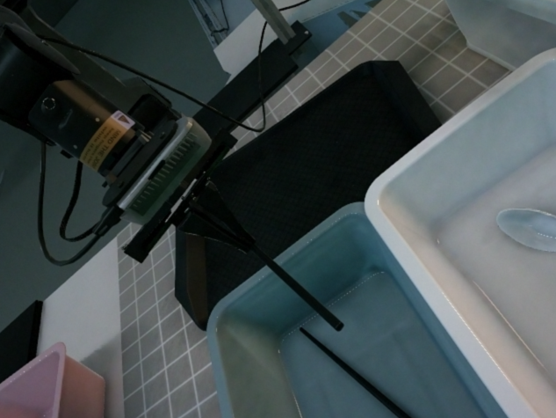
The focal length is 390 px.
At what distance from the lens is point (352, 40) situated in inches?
26.17

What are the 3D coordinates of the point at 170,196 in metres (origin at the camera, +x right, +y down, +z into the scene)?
(-0.089, -0.010, 0.327)

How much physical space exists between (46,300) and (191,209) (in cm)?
71.7

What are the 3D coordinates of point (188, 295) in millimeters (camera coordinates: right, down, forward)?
(-129, 125, 561)

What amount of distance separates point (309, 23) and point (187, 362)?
682mm

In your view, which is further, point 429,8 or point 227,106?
point 227,106

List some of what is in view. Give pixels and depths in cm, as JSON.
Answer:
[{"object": "spoon", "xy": [523, 231], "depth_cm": 34.9}]

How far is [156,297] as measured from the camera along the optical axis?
653mm

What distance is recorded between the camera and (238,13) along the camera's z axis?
3.643ft

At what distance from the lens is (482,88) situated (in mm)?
464

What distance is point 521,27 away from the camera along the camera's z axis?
1.206 ft

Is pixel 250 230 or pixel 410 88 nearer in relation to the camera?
pixel 410 88

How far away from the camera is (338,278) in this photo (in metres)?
0.426

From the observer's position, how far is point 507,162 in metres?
0.378

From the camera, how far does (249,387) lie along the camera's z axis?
15.22 inches

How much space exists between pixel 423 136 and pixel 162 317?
47.2 cm

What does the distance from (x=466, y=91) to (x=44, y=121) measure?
457 mm

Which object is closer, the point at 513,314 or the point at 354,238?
the point at 513,314
